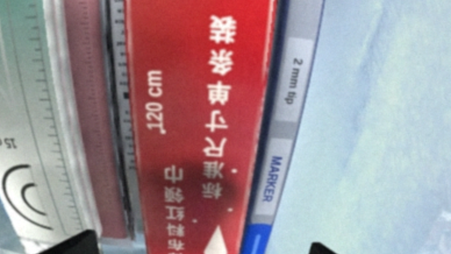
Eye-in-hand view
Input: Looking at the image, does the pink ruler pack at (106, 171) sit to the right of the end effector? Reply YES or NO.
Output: NO
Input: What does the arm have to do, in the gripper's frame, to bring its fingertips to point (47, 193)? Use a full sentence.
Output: In the gripper's own frame, the offset from the fingertips to point (47, 193) is 96 millimeters left, 18 millimeters down and 60 millimeters forward.
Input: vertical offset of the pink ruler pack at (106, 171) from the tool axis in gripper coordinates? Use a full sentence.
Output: The up/down offset of the pink ruler pack at (106, 171) from the tool axis, in gripper coordinates, is 10 millimeters down.
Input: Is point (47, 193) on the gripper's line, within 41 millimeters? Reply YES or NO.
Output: NO
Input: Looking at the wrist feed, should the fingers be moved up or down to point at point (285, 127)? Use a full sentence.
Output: For the fingers to point right at point (285, 127), the wrist-cam view says move up.
